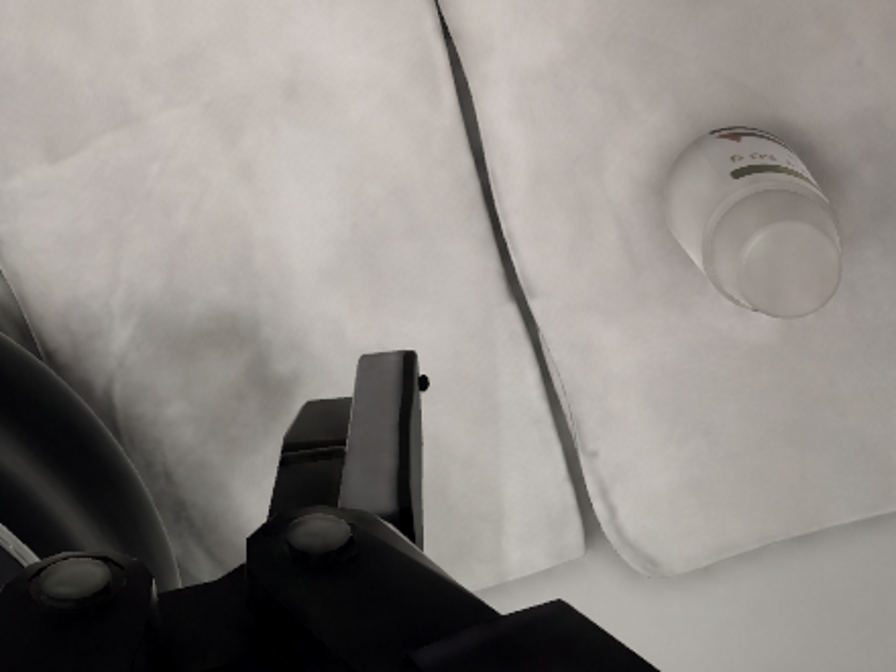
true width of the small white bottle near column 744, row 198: 3.8cm
